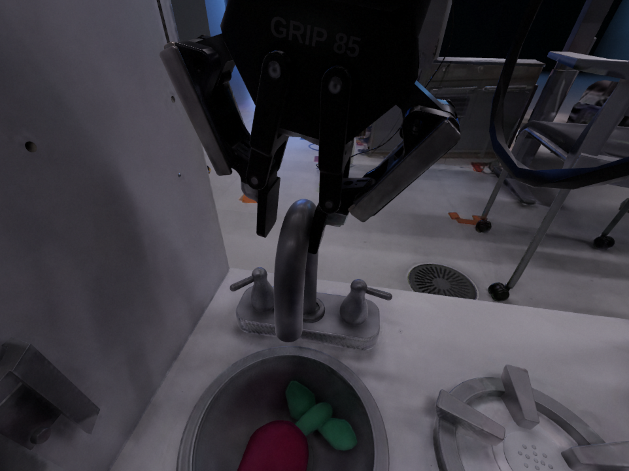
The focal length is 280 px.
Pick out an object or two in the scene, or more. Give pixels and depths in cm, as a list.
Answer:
- toy tap knob (353, 307): 27.1 cm
- toy tap spout (298, 274): 16.4 cm

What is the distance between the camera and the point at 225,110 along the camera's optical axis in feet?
0.51

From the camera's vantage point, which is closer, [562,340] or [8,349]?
[8,349]

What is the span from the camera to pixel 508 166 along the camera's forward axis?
0.13m

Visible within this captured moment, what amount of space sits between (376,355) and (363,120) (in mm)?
229

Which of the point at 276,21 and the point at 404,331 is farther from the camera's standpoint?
the point at 404,331

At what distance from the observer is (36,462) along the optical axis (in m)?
0.12

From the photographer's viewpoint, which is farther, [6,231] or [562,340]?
[562,340]

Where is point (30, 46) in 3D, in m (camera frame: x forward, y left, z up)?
(0.135, 0.133, 0.087)

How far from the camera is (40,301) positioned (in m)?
0.14

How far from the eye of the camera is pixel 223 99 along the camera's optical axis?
15.7 cm

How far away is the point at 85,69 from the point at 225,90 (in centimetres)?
8.3

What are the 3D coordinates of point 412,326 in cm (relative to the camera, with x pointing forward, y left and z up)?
(30.5, -10.9, -10.4)

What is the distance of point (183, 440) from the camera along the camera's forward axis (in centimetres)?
20.2

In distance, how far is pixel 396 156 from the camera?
0.15 meters

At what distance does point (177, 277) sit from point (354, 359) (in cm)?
19.1

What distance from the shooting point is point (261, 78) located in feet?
0.40

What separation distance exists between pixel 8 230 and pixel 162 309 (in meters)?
0.13
